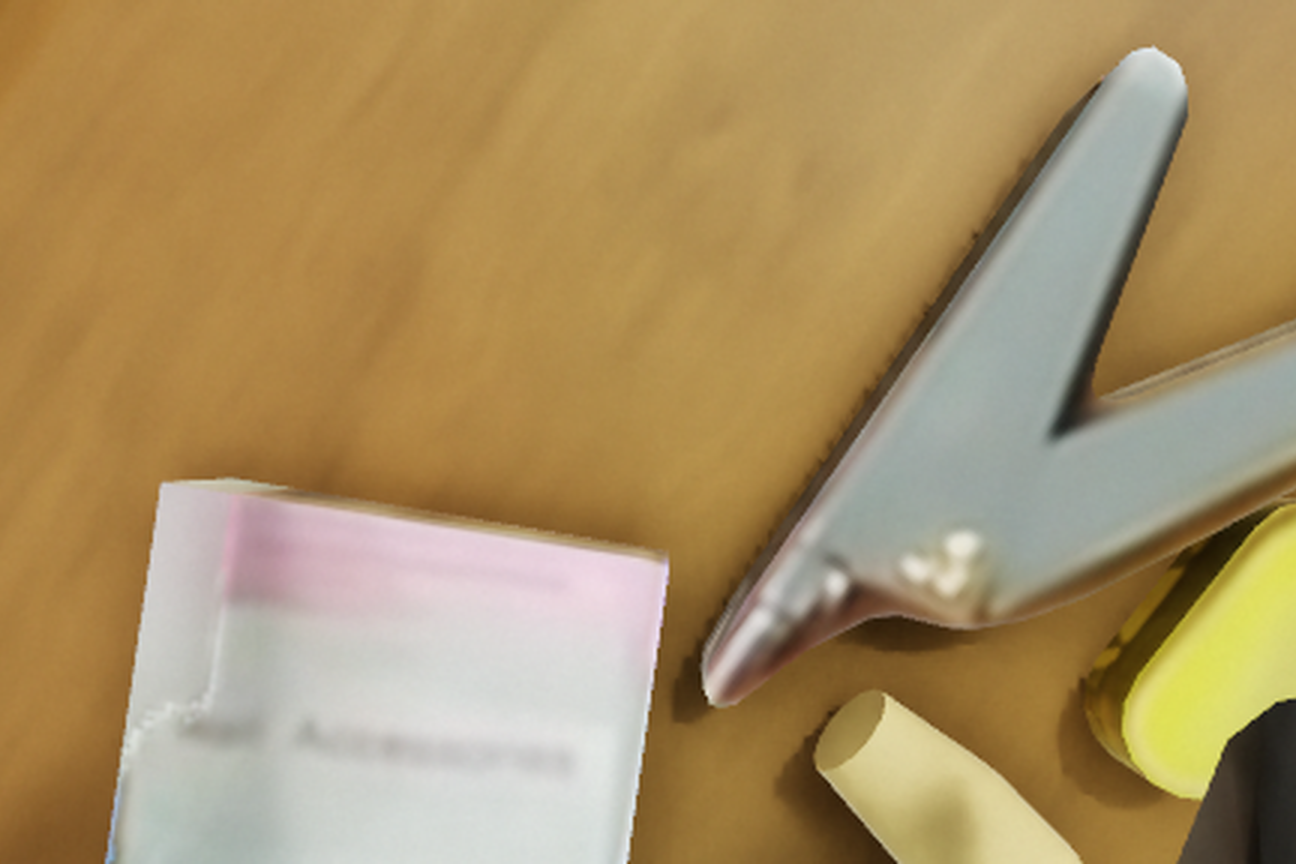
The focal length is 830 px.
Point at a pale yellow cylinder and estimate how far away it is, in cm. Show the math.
Location: (889, 748)
Edges: (891, 854), (983, 762)
Size in the image = √((983 − 891)² + (854 − 762)²) = 130 px
Real size ≈ 1.8 cm
Distance from the camera = focal length × real size ÷ size in the image = 830 × 1.8 ÷ 130 = 11.5 cm
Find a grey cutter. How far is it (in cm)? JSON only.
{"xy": [1114, 487], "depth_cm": 11.6}
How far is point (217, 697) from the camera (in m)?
0.114
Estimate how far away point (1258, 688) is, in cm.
11.5
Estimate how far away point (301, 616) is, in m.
0.113
